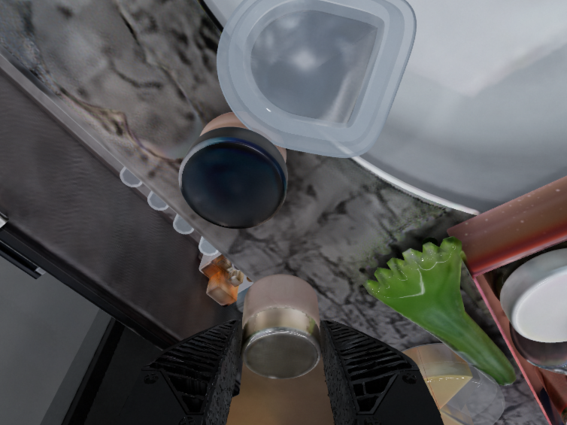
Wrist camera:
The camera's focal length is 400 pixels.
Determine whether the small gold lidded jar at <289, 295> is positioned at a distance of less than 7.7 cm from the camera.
nope
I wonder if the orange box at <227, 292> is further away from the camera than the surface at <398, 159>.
yep
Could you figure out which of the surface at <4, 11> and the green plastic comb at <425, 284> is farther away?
the green plastic comb at <425, 284>
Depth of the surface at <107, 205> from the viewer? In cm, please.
about 59.4 cm
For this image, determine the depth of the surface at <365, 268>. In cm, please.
about 24.1 cm
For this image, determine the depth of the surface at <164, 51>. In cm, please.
about 17.1 cm
